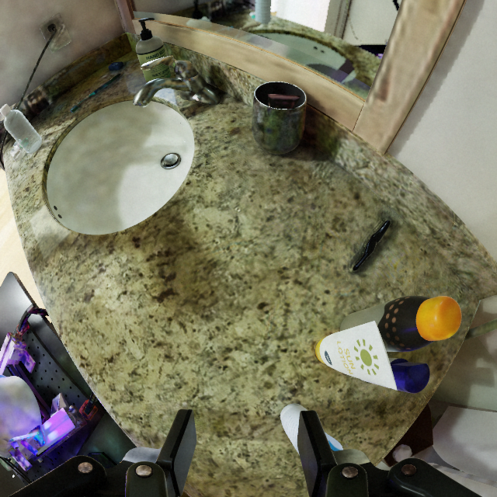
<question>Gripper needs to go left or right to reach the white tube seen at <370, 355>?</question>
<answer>right</answer>
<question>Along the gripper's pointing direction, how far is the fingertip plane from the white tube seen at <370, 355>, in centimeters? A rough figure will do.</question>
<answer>around 8 cm</answer>
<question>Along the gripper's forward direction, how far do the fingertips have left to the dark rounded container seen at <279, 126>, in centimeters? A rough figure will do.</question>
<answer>around 24 cm</answer>
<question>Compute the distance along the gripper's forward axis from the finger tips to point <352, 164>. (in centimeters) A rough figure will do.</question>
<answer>around 29 cm</answer>
